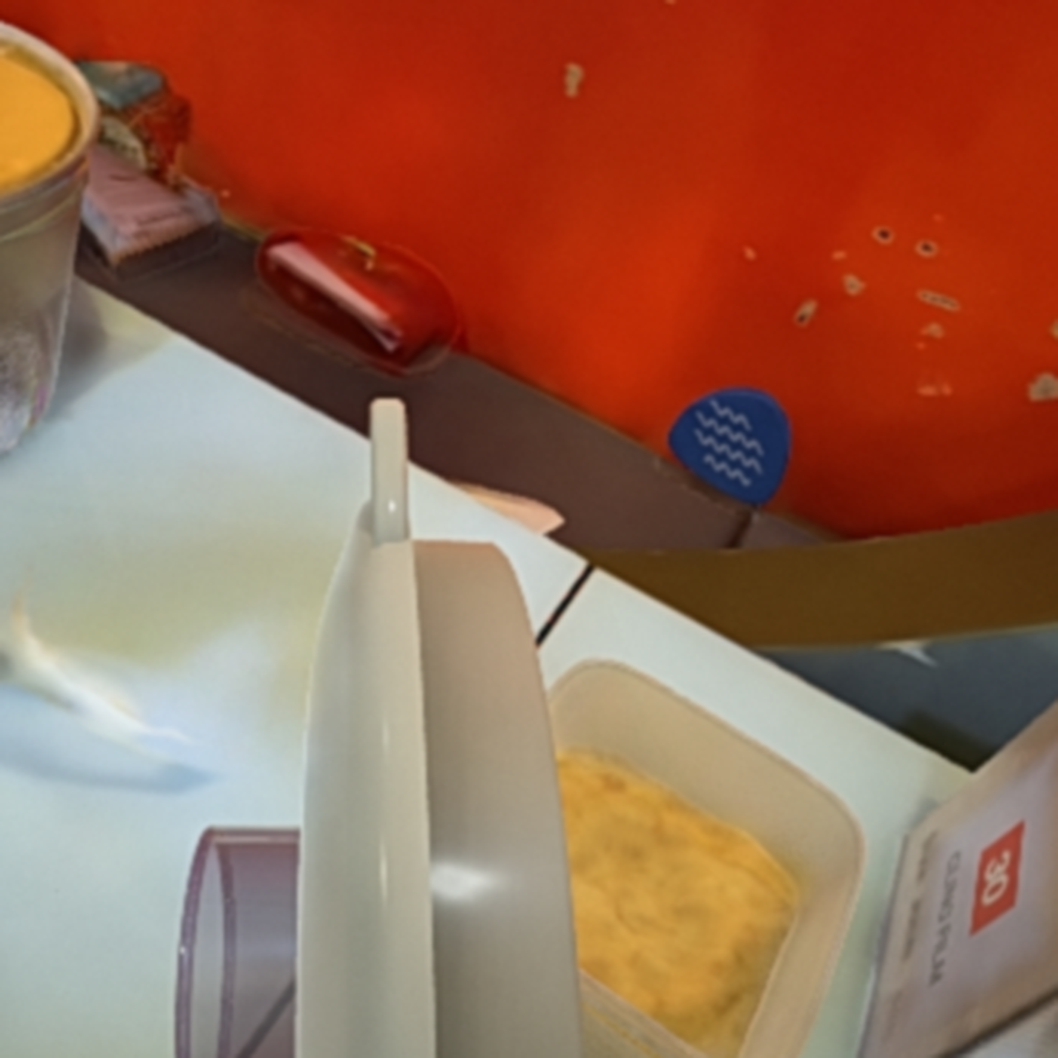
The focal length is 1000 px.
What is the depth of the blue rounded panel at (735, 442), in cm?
141.8
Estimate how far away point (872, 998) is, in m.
0.400
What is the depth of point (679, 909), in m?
0.329
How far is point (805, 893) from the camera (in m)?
0.328
